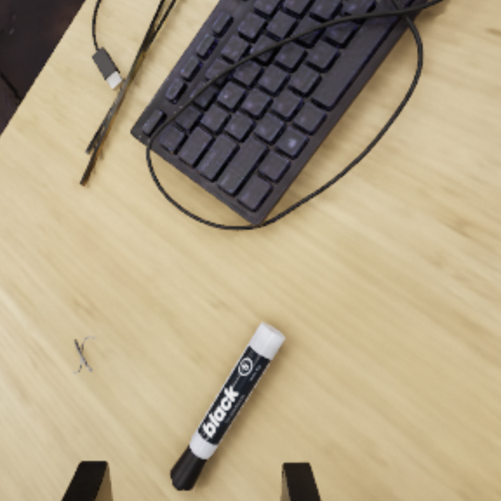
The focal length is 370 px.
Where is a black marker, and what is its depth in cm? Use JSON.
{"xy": [261, 343], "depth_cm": 23.3}
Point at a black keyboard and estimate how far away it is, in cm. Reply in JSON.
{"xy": [253, 169], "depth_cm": 25.1}
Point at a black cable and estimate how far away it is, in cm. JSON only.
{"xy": [148, 160], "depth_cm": 25.7}
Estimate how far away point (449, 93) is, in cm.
23.4
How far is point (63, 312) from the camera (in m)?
0.313
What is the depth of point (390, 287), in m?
0.229
